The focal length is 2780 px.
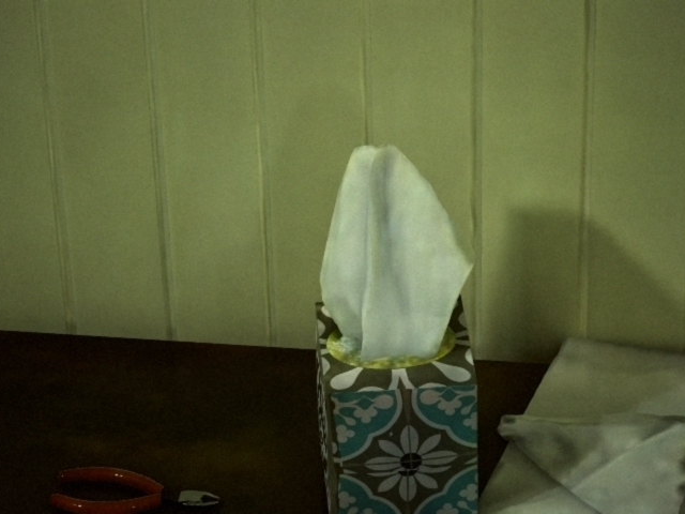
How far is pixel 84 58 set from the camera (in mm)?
2140

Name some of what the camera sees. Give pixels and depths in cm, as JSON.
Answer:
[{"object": "crumpled white cloth", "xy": [638, 453], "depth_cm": 207.2}, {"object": "side cutters", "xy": [148, 483], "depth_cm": 209.2}]

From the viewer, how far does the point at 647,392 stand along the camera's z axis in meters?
2.179

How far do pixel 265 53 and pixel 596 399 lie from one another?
37.5 cm

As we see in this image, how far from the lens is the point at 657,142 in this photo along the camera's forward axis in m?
2.112

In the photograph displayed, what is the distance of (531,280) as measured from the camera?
220.0 centimetres

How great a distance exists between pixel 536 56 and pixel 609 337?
0.864 feet

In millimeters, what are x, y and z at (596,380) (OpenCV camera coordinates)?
(200, 97, 2196)

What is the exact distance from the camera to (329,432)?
200.2cm

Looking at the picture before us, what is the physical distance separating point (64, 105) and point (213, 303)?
0.693 feet

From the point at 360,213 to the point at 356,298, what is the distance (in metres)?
0.062

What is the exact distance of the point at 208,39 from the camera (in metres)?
2.115

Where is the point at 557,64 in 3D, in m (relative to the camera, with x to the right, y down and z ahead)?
(0.161, -0.144, 2.086)

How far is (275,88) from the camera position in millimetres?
2132

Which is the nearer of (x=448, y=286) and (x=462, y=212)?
(x=448, y=286)

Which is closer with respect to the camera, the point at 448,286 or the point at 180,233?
the point at 448,286

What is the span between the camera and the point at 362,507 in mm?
2043
